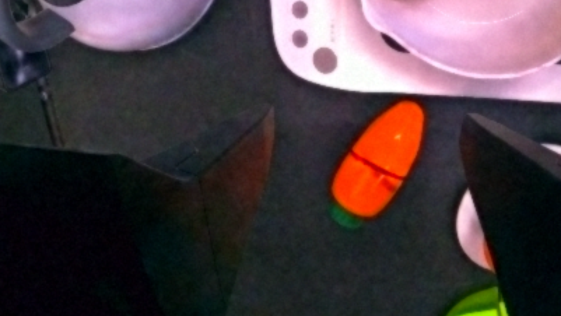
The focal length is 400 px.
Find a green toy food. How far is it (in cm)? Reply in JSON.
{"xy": [467, 315], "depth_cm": 24.9}
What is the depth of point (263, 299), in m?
0.30
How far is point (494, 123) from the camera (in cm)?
10.0
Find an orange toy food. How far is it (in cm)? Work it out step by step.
Location: (396, 157)
Opposite edges: (377, 164), (409, 100)
Span in pixels = sqrt((409 - 377)**2 + (164 - 100)**2) = 72 px
Real span ~ 3.9 cm
Distance = focal length * real span / span in pixels = 400 * 3.9 / 72 = 21.7 cm
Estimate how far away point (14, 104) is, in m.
0.54
